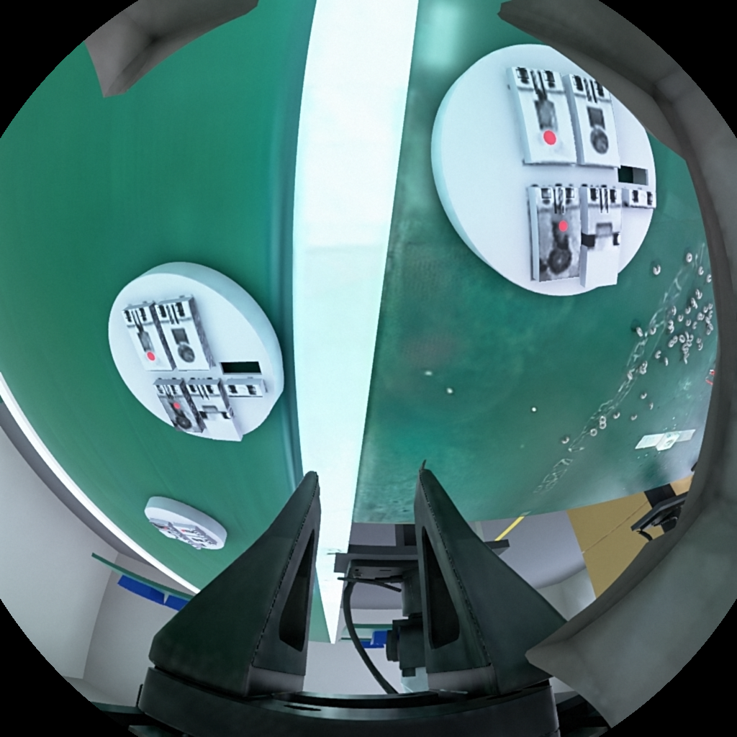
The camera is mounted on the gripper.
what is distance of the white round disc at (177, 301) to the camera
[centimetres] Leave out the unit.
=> 11
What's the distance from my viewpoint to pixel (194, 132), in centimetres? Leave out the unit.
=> 8
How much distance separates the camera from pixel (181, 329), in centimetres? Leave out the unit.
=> 12
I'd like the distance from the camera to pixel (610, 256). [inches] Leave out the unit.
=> 4
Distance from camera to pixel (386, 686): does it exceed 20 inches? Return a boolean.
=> False
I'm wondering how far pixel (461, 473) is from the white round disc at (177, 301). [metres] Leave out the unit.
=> 0.21
